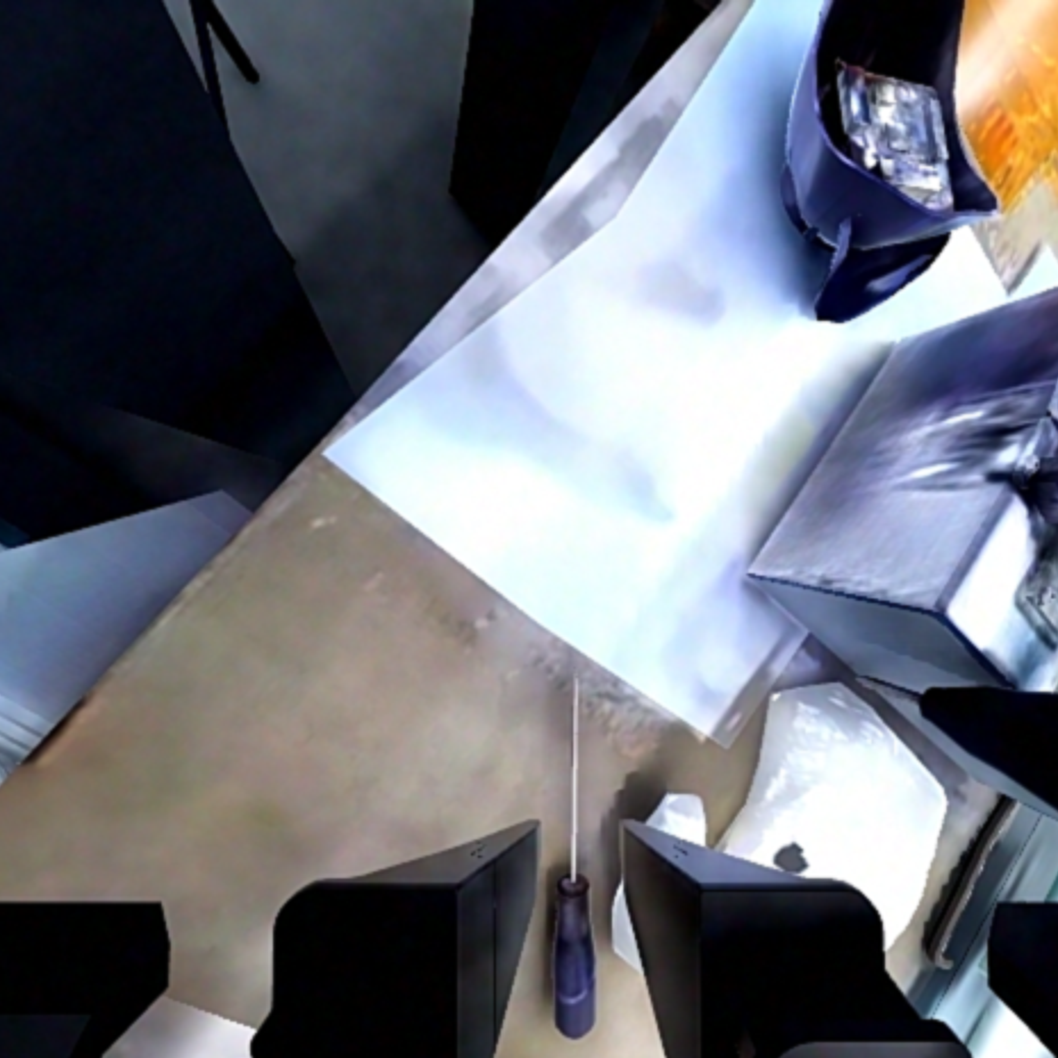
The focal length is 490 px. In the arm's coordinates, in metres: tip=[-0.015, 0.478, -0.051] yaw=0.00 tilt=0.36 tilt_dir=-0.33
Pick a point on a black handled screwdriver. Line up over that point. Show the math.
Black handled screwdriver: at (569, 986)
Going straight down, the gripper lands at: (547, 770)
Offset right in the picture: about 0.004 m
Offset up in the picture: about -0.072 m
Picture right, in the arm's axes = (cos(yaw), sin(yaw)) = (cos(0.00), sin(0.00)) = (1.000, 0.000)
Picture up, in the arm's axes = (-sin(yaw), cos(yaw)) = (0.000, 1.000)
Move = offset right * picture right + offset up * picture up = 0.004 * (1.000, 0.000) + (-0.072) * (0.000, 1.000) = (0.004, -0.072) m
Goal = tip + move = (-0.015, 0.478) + (0.004, -0.072) = (-0.011, 0.406) m
Distance to move = sqrt(0.004^2 + (-0.072)^2) = 0.072 m
Already lined up (within 0.02 m)? 0.072 >= 0.02, so no
